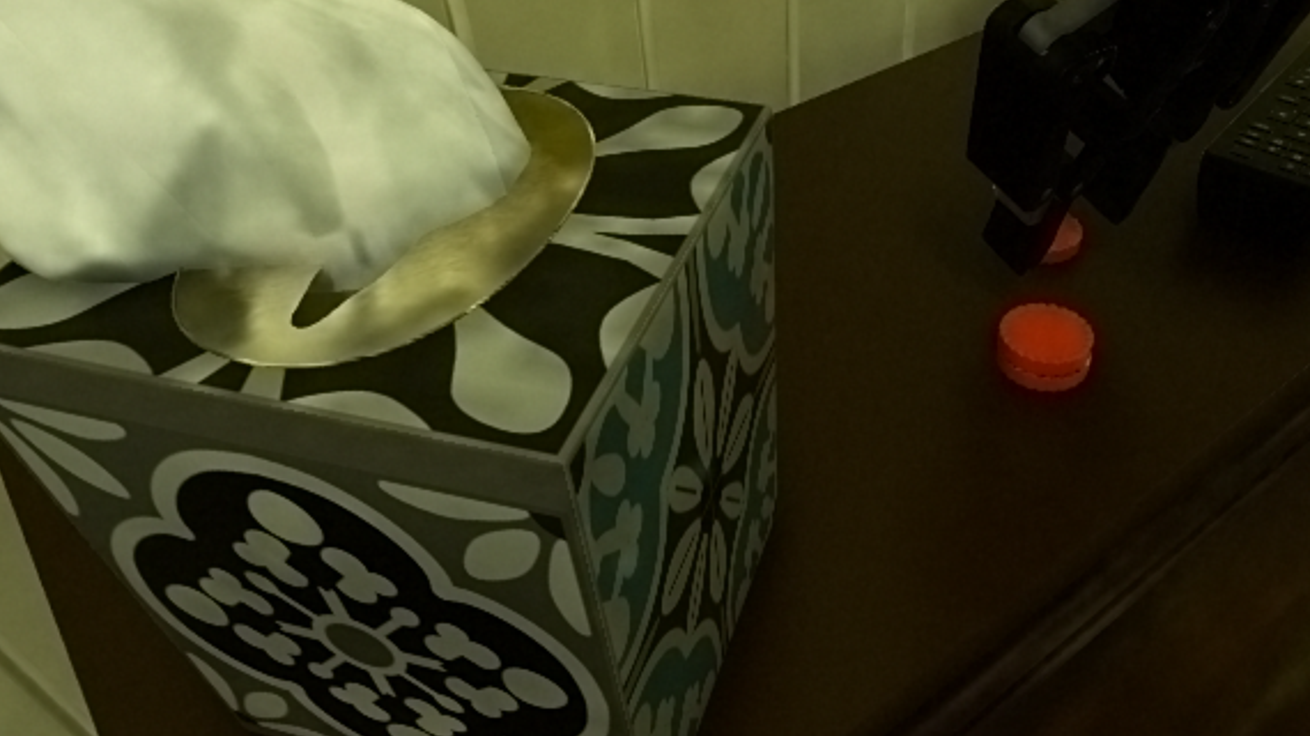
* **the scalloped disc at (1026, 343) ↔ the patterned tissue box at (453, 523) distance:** 23.1 centimeters.
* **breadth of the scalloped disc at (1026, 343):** 3.2 centimeters.
